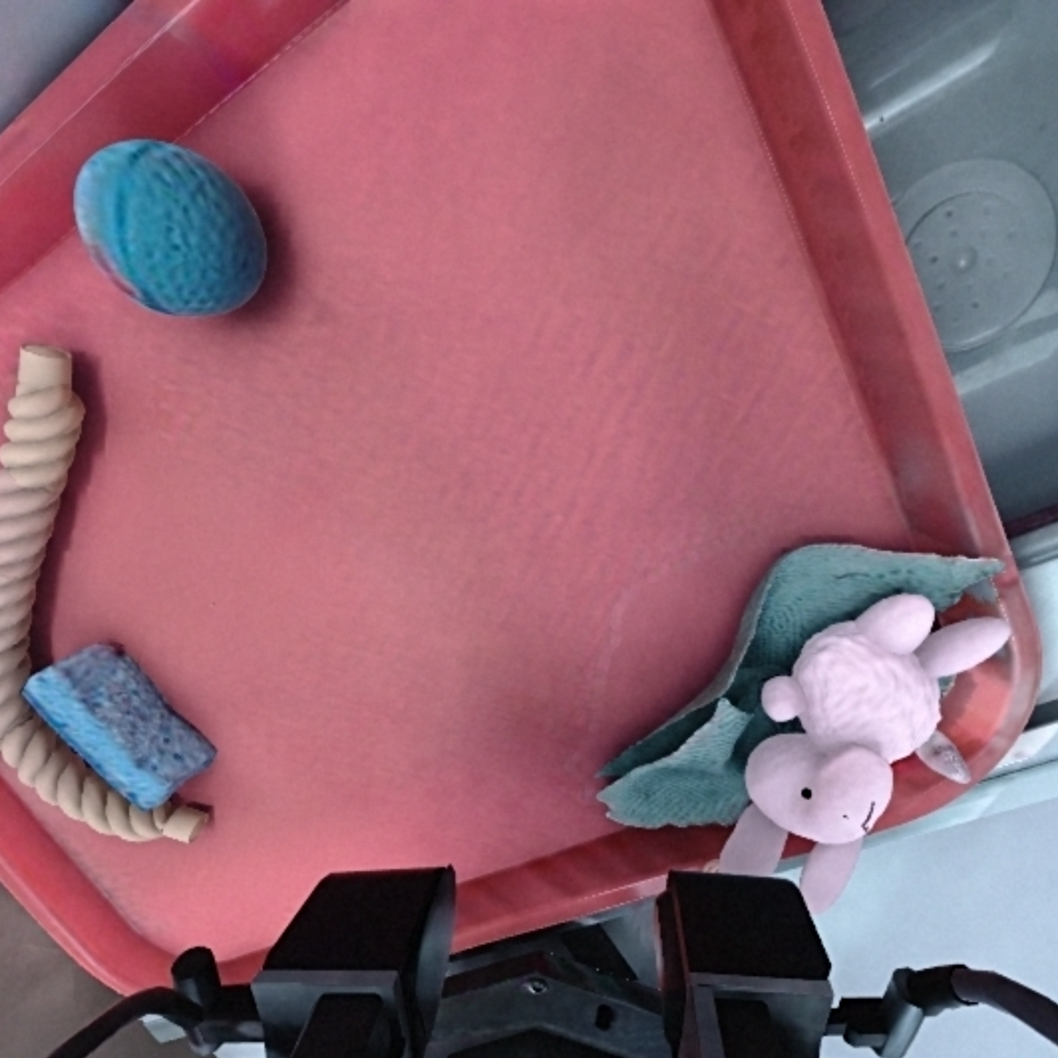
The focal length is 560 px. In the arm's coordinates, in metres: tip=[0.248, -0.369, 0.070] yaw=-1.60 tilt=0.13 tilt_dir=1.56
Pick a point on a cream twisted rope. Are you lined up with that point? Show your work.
Cream twisted rope: at (60, 416)
Spot straight below the gripper: (591, 712)
Error right in the image ≈ -0.169 m
Error up in the image ≈ 0.103 m
Image right, in the arm's axes = (cos(yaw), sin(yaw)) = (cos(-1.60), sin(-1.60)) = (-0.029, -1.000)
Image up, in the arm's axes = (-sin(yaw), cos(yaw)) = (1.000, -0.029)
Move = error right × image right + error up × image up = -0.169 × (-0.029, -1.000) + 0.103 × (1.000, -0.029) = (0.108, 0.166) m
Goal = tip + move = (0.248, -0.369) + (0.108, 0.166) = (0.356, -0.203) m
Distance to move = √(0.108² + 0.166²) = 0.198 m
Lined up (within 0.02 m)? 0.198 ≥ 0.02, so no
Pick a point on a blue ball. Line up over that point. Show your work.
Blue ball: at (179, 225)
Spot straight below the gripper: (591, 712)
Error right in the image ≈ -0.096 m
Error up in the image ≈ 0.149 m
Image right, in the arm's axes = (cos(yaw), sin(yaw)) = (cos(-1.60), sin(-1.60)) = (-0.029, -1.000)
Image up, in the arm's axes = (-sin(yaw), cos(yaw)) = (1.000, -0.029)
Move = error right × image right + error up × image up = -0.096 × (-0.029, -1.000) + 0.149 × (1.000, -0.029) = (0.152, 0.092) m
Goal = tip + move = (0.248, -0.369) + (0.152, 0.092) = (0.400, -0.277) m
Distance to move = √(0.152² + 0.092²) = 0.178 m
Lined up already (within 0.02 m)? 0.178 ≥ 0.02, so no
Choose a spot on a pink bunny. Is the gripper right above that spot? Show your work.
Pink bunny: at (876, 708)
Spot straight below the gripper: (591, 712)
Error right in the image ≈ 0.080 m
Error up in the image ≈ 0.030 m
Image right, in the arm's axes = (cos(yaw), sin(yaw)) = (cos(-1.60), sin(-1.60)) = (-0.029, -1.000)
Image up, in the arm's axes = (-sin(yaw), cos(yaw)) = (1.000, -0.029)
Move = error right × image right + error up × image up = 0.080 × (-0.029, -1.000) + 0.030 × (1.000, -0.029) = (0.028, -0.081) m
Goal = tip + move = (0.248, -0.369) + (0.028, -0.081) = (0.276, -0.450) m
Distance to move = √(0.028² + (-0.081)²) = 0.086 m
Lined up (within 0.02 m)? 0.086 ≥ 0.02, so no
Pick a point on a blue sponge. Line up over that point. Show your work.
Blue sponge: at (160, 746)
Spot straight below the gripper: (591, 712)
Error right in the image ≈ -0.167 m
Error up in the image ≈ -0.019 m
Image right, in the arm's axes = (cos(yaw), sin(yaw)) = (cos(-1.60), sin(-1.60)) = (-0.029, -1.000)
Image up, in the arm's axes = (-sin(yaw), cos(yaw)) = (1.000, -0.029)
Move = error right × image right + error up × image up = -0.167 × (-0.029, -1.000) + (-0.019) × (1.000, -0.029) = (-0.014, 0.168) m
Goal = tip + move = (0.248, -0.369) + (-0.014, 0.168) = (0.234, -0.201) m
Distance to move = √((-0.014)² + 0.168²) = 0.169 m
Lined up already (within 0.02 m)? 0.169 ≥ 0.02, so no
